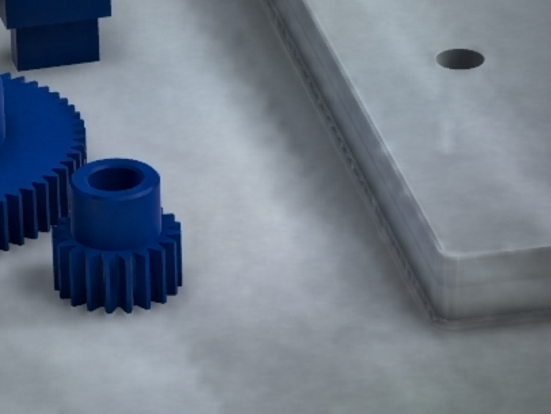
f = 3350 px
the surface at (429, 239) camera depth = 57 centimetres
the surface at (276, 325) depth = 57 centimetres
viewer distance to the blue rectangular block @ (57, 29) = 66 centimetres
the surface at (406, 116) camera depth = 61 centimetres
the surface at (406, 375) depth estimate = 55 centimetres
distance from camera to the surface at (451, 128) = 60 centimetres
